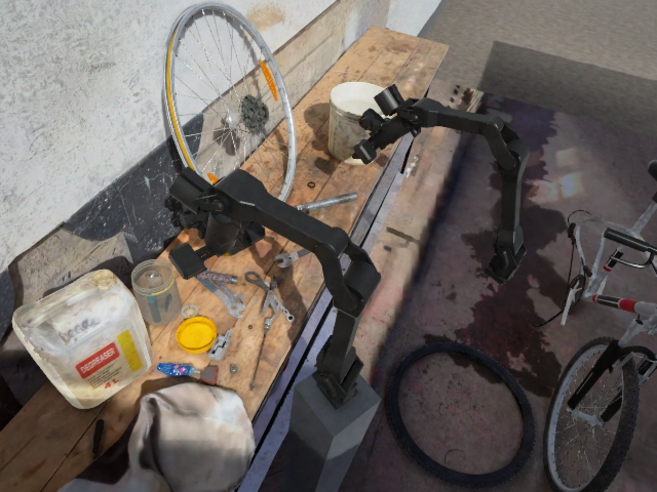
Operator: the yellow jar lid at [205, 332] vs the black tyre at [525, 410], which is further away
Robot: The black tyre
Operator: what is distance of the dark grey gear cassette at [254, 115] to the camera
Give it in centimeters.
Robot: Around 117.8 cm
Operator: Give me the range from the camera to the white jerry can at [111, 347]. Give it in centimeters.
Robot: Around 83.0 cm
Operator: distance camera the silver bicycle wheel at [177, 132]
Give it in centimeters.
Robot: Around 98.5 cm
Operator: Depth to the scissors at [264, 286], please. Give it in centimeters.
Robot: Around 114.5 cm
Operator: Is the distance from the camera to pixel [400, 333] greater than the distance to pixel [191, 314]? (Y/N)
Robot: Y
